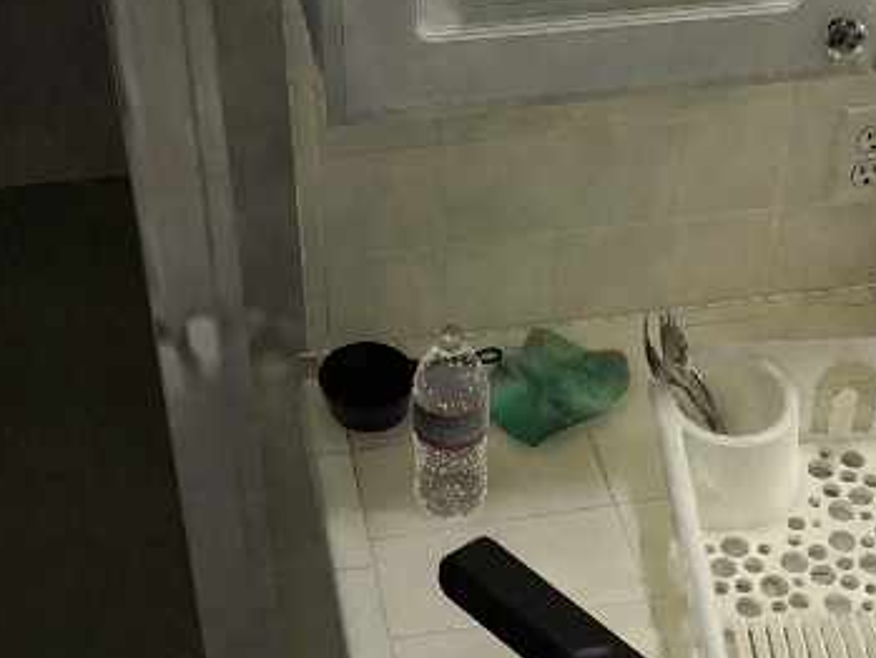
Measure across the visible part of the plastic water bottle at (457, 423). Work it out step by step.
True span ≈ 6.2 cm
Edge pixels: (414, 423), (489, 423)
Apparent span = 489 - 414 = 75 px
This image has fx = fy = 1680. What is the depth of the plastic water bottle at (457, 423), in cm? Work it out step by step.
Distance from the camera = focal length * true span / apparent span = 1680 * 6.2 / 75 = 138.9 cm
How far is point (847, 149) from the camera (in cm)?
158.2
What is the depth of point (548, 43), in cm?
108.3
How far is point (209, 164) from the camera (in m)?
1.44
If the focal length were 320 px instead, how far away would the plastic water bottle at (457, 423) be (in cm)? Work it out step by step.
Distance from the camera = focal length * true span / apparent span = 320 * 6.2 / 75 = 26.5 cm
